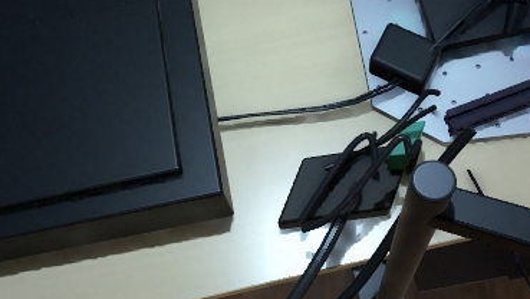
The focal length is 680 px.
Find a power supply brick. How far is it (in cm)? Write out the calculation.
Location: (401, 46)
Endpoints: (376, 45), (432, 71)
Span in pixels = sqrt((432 - 376)^2 + (71 - 45)^2) = 62 px
Real span ≈ 7.3 cm
Depth = focal length * real span / span in pixels = 680 * 7.3 / 62 = 80.1 cm
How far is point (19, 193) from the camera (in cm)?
76.7
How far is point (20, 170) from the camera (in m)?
0.78
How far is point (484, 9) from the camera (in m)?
0.81
